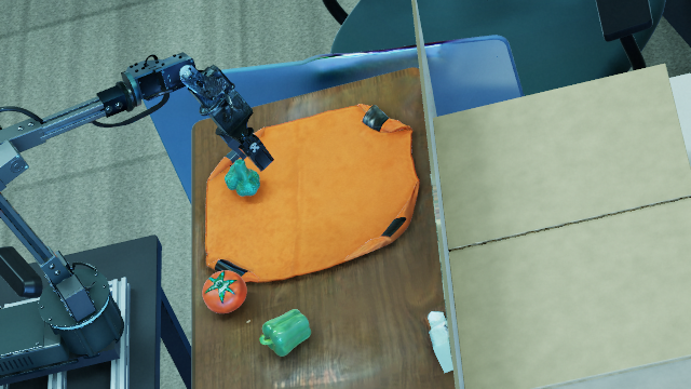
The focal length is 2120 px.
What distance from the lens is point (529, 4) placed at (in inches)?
134.01

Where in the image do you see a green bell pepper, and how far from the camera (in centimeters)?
(282, 334), 270.2 centimeters

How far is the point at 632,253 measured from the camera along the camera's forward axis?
262.1 cm

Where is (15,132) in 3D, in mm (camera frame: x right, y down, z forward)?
(-409, -77, 2630)

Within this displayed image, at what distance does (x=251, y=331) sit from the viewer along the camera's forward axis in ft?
9.12

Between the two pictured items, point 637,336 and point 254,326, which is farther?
point 254,326

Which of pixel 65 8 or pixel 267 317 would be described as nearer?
pixel 267 317

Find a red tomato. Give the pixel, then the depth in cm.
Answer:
(233, 287), 278.3 cm

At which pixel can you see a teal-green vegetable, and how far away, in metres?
(248, 184), 2.934 metres

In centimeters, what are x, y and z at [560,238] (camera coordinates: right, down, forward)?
(27.1, 5.5, 267.1)

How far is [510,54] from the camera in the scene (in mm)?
3054

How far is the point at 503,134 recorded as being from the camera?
111.32 inches

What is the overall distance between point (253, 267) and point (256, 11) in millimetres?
1688

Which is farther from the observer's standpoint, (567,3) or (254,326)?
(567,3)

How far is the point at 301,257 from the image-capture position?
2.84m

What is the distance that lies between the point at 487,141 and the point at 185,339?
62.9 cm

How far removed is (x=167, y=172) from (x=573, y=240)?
5.458ft

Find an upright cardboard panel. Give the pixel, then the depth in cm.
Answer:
(429, 117), 274.9 cm

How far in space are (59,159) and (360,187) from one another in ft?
5.01

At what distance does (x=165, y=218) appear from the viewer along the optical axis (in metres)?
4.10

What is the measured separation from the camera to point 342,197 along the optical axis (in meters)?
2.90
